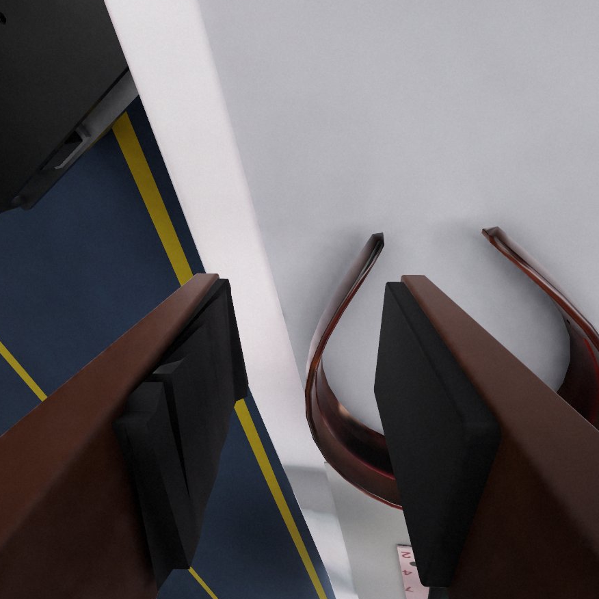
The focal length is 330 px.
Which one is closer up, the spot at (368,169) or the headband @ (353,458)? The spot at (368,169).
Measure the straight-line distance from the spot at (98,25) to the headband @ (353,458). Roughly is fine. 23 inches.
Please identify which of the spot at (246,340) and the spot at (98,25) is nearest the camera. The spot at (246,340).
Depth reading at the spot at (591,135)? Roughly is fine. 4 inches.
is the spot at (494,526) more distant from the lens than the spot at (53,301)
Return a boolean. False
